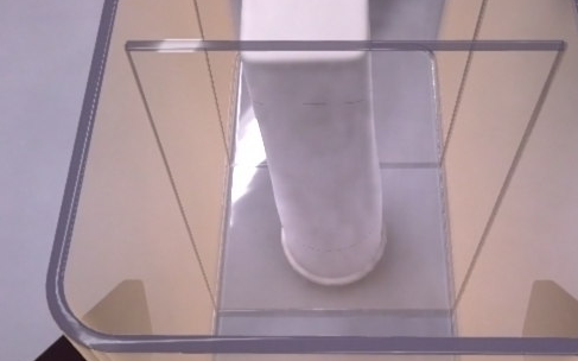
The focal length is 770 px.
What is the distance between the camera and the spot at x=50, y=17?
234 mm
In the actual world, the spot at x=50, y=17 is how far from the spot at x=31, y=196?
61 mm
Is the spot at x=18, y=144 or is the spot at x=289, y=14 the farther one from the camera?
The spot at x=18, y=144
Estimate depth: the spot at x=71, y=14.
234 mm
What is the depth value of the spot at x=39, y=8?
236 mm
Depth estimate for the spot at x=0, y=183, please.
206 mm
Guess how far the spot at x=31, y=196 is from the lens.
203 mm
